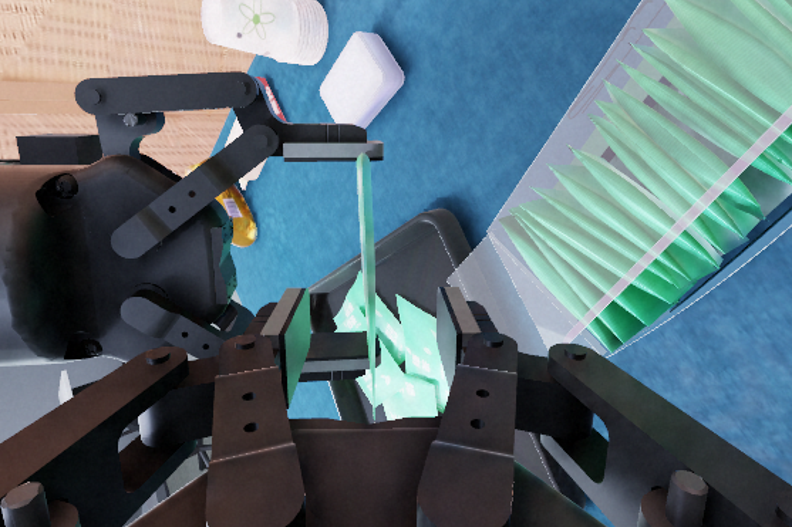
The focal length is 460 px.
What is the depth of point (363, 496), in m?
0.070
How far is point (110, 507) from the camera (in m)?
0.087
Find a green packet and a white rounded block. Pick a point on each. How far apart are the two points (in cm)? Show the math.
Green packet: at (364, 233), depth ≈ 14.6 cm
White rounded block: at (368, 67), depth ≈ 43.5 cm
Offset across the image ≈ 15.2 cm
Depth offset = 43.5 - 14.6 = 28.9 cm
Straight-line distance = √(offset across the image² + depth offset²) = √(15.2² + 28.9²) = 32.7 cm
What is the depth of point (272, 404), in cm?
8.2
